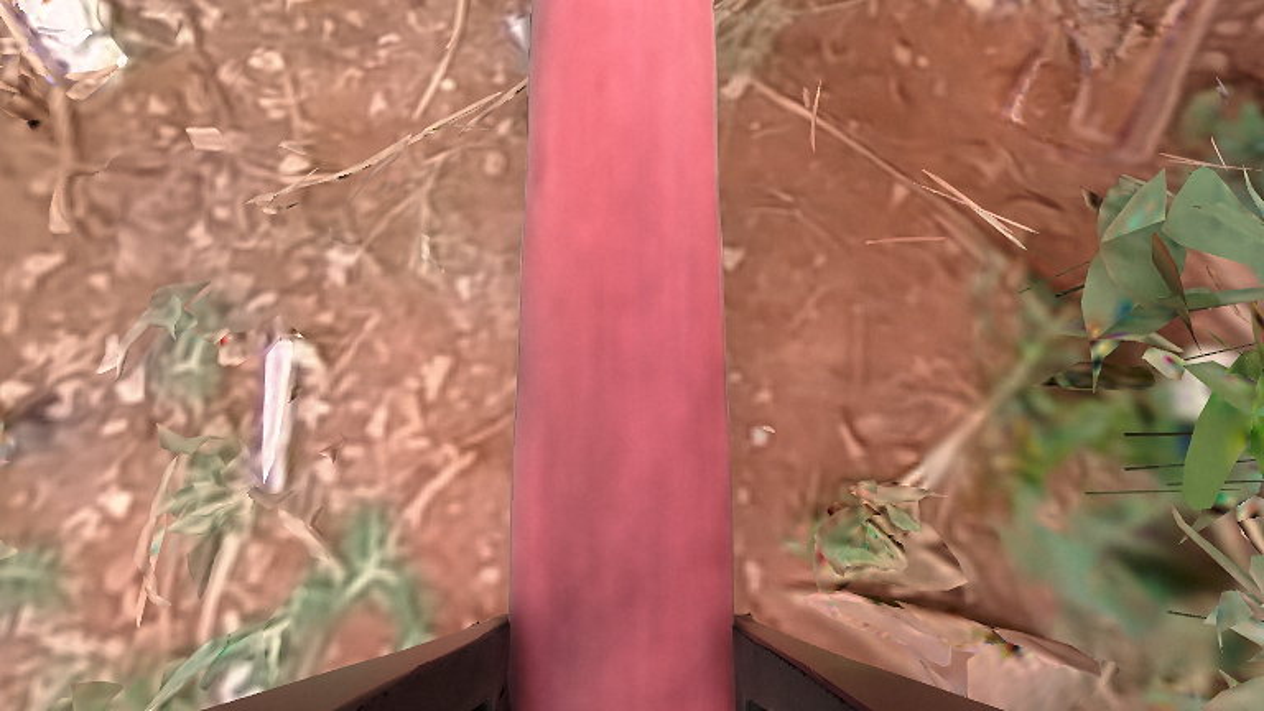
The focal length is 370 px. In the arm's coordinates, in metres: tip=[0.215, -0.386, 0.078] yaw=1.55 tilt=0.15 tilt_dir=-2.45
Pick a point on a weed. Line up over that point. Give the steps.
Weed: pixel (1154, 247)
Going straight down, the gripper lands at: (643, 551)
Error right in the image ~ 0.150 m
Error up in the image ~ 0.093 m
Image right, in the arm's axes = (cos(yaw), sin(yaw)) = (cos(1.55), sin(1.55)) = (0.021, 1.000)
Image up, in the arm's axes = (-sin(yaw), cos(yaw)) = (-1.000, 0.021)
Move = error right * image right + error up * image up = 0.150 * (0.021, 1.000) + 0.093 * (-1.000, 0.021) = (-0.090, 0.152) m
New position = tip + move = (0.215, -0.386) + (-0.090, 0.152) = (0.125, -0.234) m
Distance to move = sqrt((-0.090)**2 + 0.152**2) = 0.177 m
Already lined up (within 0.02 m)? 0.177 >= 0.02, so no
